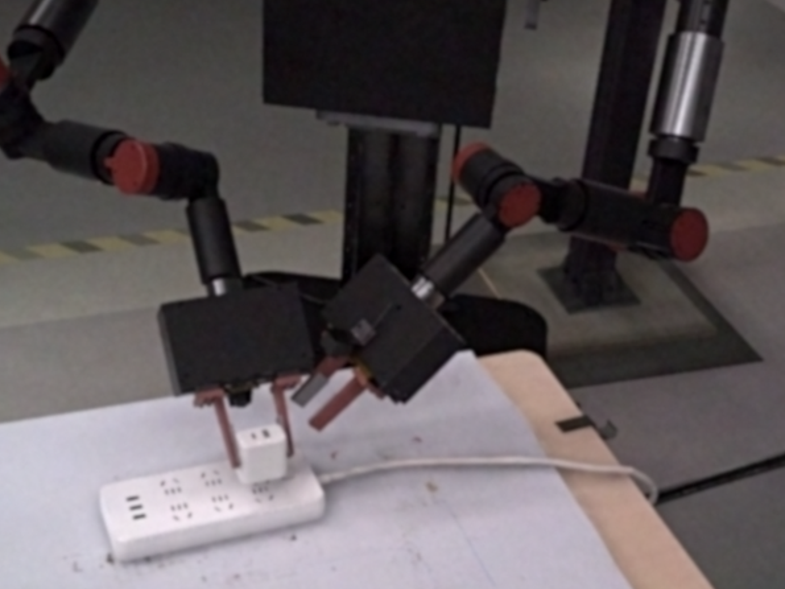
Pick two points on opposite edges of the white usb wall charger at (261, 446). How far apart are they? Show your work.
Physical span ≈ 5.4 cm
Edges: (261, 426), (261, 480)
Span in pixels = 480 − 426 = 54 px
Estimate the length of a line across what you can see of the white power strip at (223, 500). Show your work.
Physical span ≈ 23.5 cm
Edges: (105, 525), (329, 479)
Span in pixels = √((329 − 105)² + (525 − 479)²) = 229 px
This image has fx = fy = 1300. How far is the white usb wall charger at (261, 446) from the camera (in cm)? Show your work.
Depth = focal length × physical span / span in pixels = 1300 × 5.4 / 54 = 130.0 cm
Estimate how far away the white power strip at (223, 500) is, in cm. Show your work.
Depth = focal length × physical span / span in pixels = 1300 × 23.5 / 229 = 133.4 cm
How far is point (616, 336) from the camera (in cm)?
272.1
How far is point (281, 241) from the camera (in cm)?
299.1
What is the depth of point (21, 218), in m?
3.010
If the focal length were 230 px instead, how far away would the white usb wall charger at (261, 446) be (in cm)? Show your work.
Depth = focal length × physical span / span in pixels = 230 × 5.4 / 54 = 23.0 cm
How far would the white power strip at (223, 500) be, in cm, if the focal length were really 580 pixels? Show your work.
Depth = focal length × physical span / span in pixels = 580 × 23.5 / 229 = 59.5 cm
